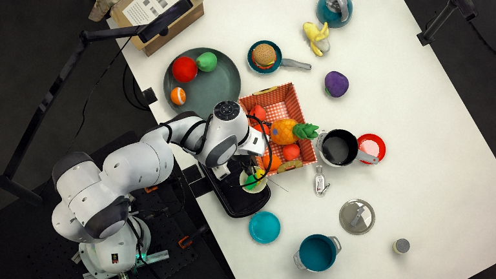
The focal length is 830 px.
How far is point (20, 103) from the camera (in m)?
3.461
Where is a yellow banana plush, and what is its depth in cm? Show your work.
Position in the image: (312, 32)
Endpoints: (315, 24), (318, 56)
Span in the image = sqrt((318 - 315)^2 + (56 - 24)^2) = 32 px
Real span: about 10.4 cm
Distance from the camera = focal length * real span / span in the image = 830 * 10.4 / 32 = 269.8 cm
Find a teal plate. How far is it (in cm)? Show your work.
Position in the image: (259, 224)
Endpoints: (248, 227), (280, 227)
Span in the image = 280 - 248 = 32 px
Real span: about 9.8 cm
Distance from the camera = focal length * real span / span in the image = 830 * 9.8 / 32 = 254.2 cm
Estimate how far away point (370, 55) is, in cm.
271.7
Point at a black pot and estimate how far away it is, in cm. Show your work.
Position in the image: (331, 145)
Endpoints: (346, 130), (348, 164)
Span in the image = sqrt((348 - 346)^2 + (164 - 130)^2) = 34 px
Real span: about 10.9 cm
Distance from the camera = focal length * real span / span in the image = 830 * 10.9 / 34 = 266.1 cm
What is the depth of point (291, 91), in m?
2.602
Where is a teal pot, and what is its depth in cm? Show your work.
Position in the image: (323, 248)
Endpoints: (301, 243), (333, 262)
Span in the image = sqrt((333 - 301)^2 + (262 - 243)^2) = 37 px
Real span: about 11.9 cm
Distance from the camera = focal length * real span / span in the image = 830 * 11.9 / 37 = 266.9 cm
